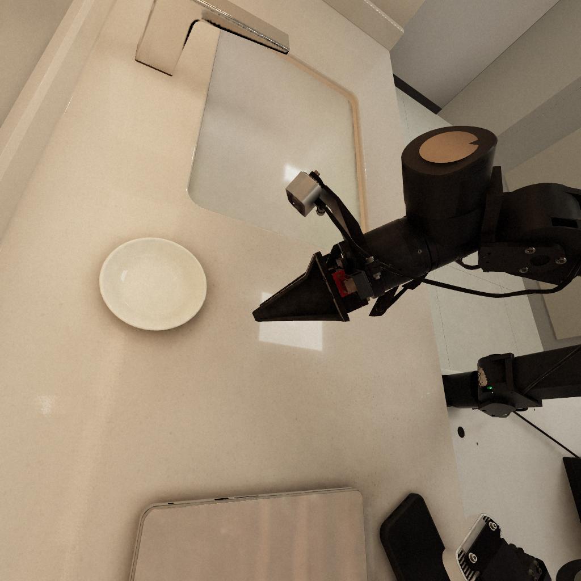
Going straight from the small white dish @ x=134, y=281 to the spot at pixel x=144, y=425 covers 140 millimetres.
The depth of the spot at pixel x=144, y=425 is 286 millimetres.
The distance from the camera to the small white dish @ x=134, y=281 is 318 millimetres.
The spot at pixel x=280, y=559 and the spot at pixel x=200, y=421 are 143 millimetres apart.
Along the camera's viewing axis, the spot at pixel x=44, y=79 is 297 millimetres out.
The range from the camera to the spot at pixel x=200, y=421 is 310 millimetres.
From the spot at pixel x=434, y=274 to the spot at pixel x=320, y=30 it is 1646 millimetres.
